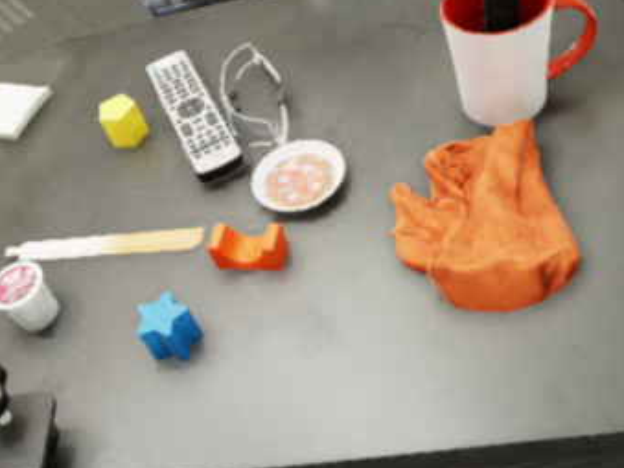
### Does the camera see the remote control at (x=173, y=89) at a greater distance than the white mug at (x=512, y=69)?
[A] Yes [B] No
[A] Yes

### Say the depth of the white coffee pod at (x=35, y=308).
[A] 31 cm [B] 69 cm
[B] 69 cm

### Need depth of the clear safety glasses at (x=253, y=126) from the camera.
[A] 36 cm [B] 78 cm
[B] 78 cm

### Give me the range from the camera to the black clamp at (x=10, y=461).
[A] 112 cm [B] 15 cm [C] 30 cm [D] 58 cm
[D] 58 cm

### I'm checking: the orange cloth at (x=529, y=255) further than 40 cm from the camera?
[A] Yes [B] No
[A] Yes

